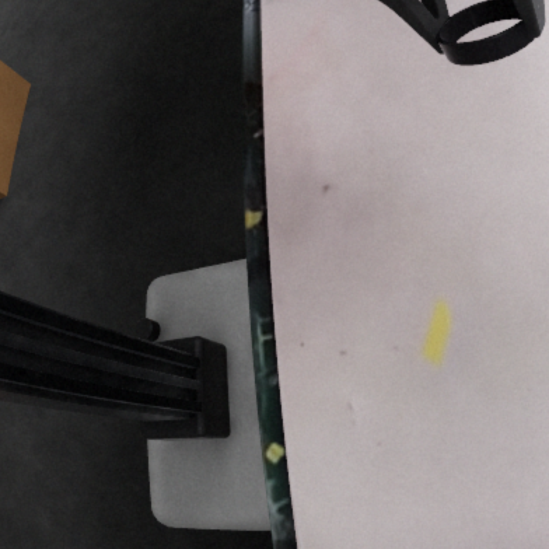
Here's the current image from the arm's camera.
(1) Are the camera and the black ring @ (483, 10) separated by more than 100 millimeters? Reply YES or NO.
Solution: YES
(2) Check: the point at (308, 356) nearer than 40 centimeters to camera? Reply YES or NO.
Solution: YES
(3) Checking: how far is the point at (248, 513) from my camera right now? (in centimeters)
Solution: About 82.9 centimeters.
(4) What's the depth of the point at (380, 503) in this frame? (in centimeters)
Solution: The depth is 24.0 centimeters.
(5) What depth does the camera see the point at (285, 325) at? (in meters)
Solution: Its depth is about 0.287 meters.
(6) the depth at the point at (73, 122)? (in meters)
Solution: About 1.648 meters.
